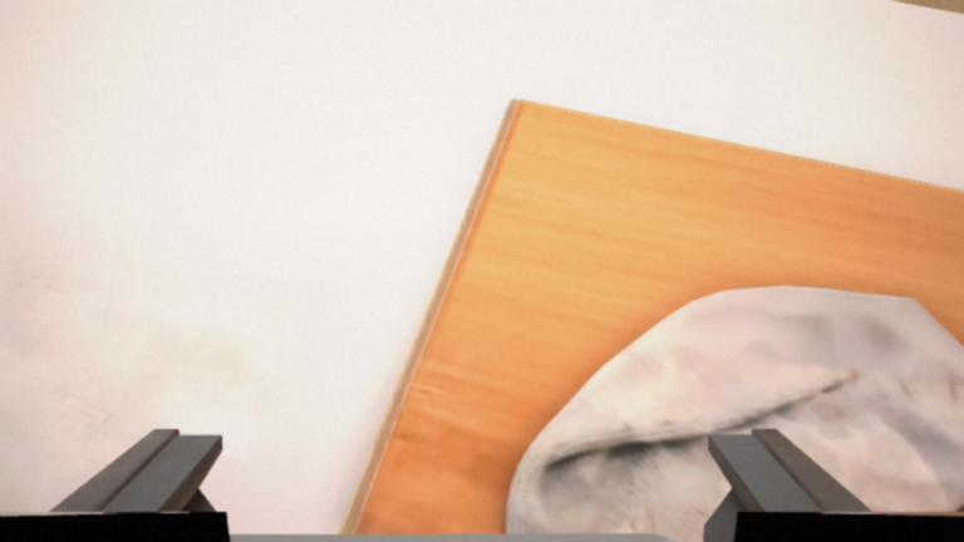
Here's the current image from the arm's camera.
Tell me the along-axis distance from the gripper's tips to point <477, 476>. Reply in plain English.
Only counting the approach direction, point <477, 476> is forward of the fingertip plane by 11.0 cm.

tell me up or down in the wrist image to point at point <477, 476>
Reply in plain English.
For the fingers to point right at point <477, 476>, the wrist-cam view says move down.

Measure the sideways offset of point <144, 53> from the jaws. Reply in plain English.
The lateral offset of point <144, 53> from the gripper fingertips is 17.9 cm to the left.

wrist view, fingers at point <144, 53>, up or down? Reply in plain English.
In this camera frame, the fingers aim at point <144, 53> once they move up.

